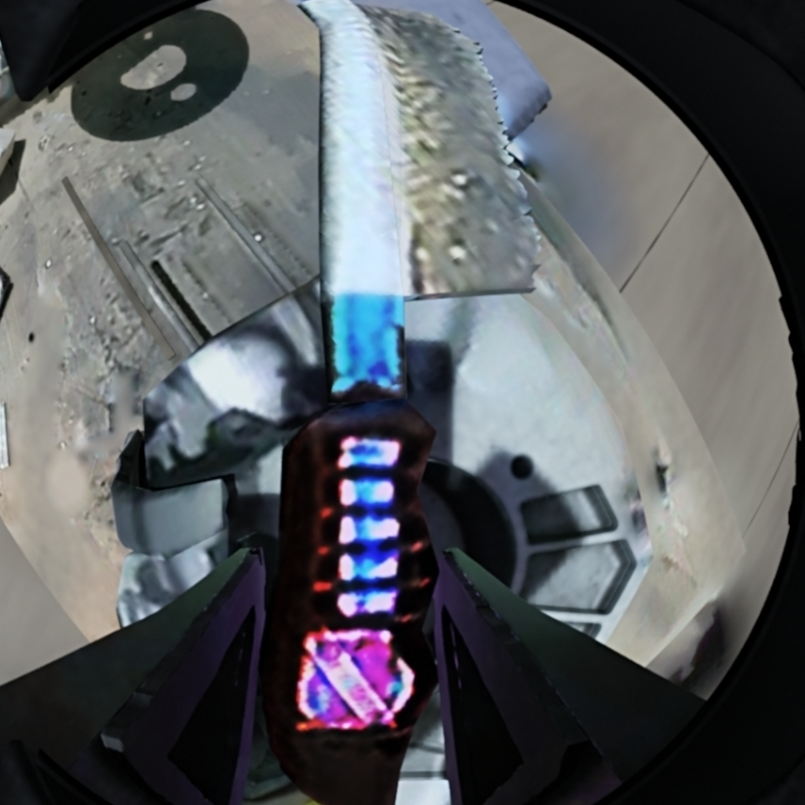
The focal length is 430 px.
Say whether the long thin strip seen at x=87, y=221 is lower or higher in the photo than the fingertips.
In the photo, the long thin strip seen at x=87, y=221 appears higher than the fingertips.
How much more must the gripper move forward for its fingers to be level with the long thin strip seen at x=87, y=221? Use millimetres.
Close to 226 mm.
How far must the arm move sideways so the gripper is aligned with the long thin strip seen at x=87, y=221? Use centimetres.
21 cm left, roughly.
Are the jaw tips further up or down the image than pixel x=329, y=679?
The jaw tips are further up in the image.
